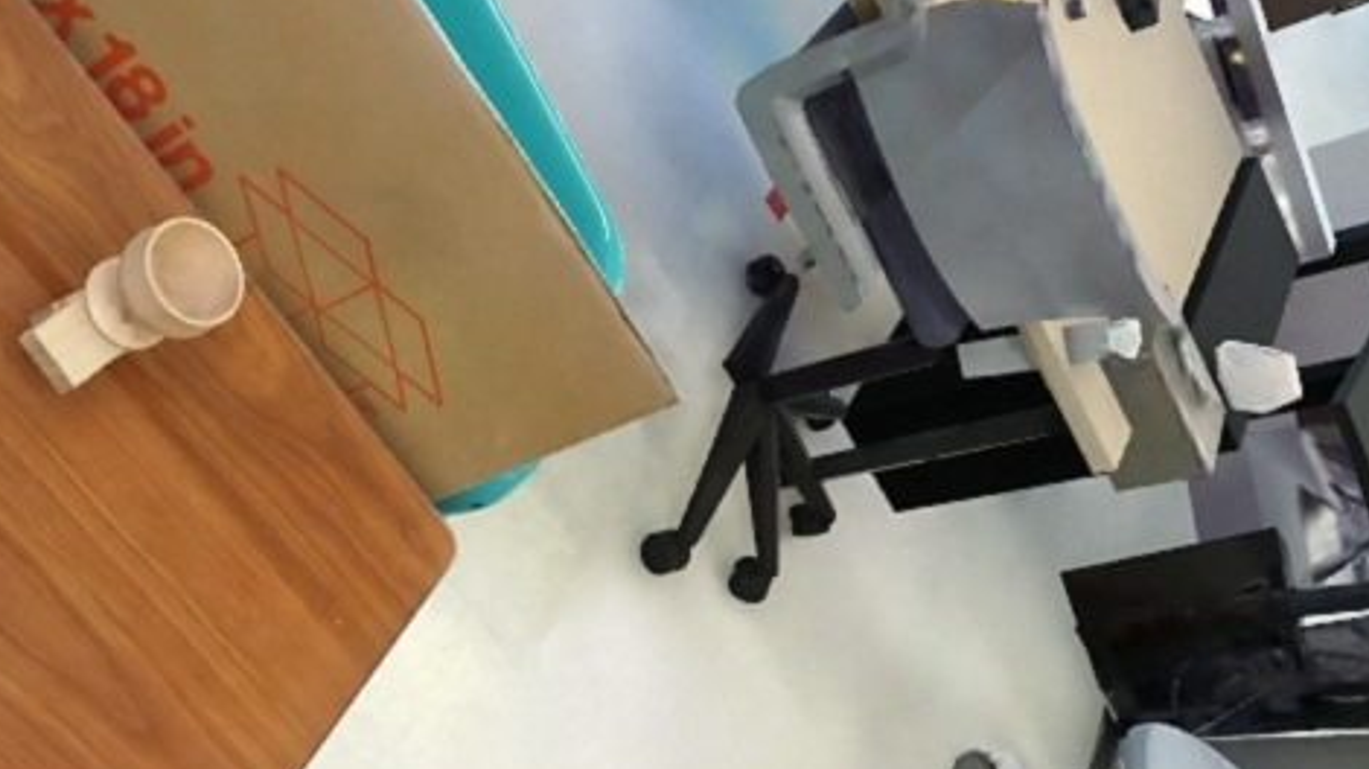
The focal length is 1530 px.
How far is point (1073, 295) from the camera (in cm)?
168.5
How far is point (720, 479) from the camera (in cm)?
210.7
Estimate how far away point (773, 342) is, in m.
2.23
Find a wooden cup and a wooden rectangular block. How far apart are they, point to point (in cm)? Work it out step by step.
Wooden cup: at (173, 278), depth ≈ 66.3 cm
Wooden rectangular block: at (71, 362), depth ≈ 65.4 cm
Gap in the image plane ≈ 5.6 cm
Depth gap = 66.3 − 65.4 = 0.9 cm
Distance = √(gap in the image plane² + depth gap²) = √(5.6² + 0.9²) = 5.7 cm
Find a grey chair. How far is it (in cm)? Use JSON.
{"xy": [1015, 202], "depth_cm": 162.5}
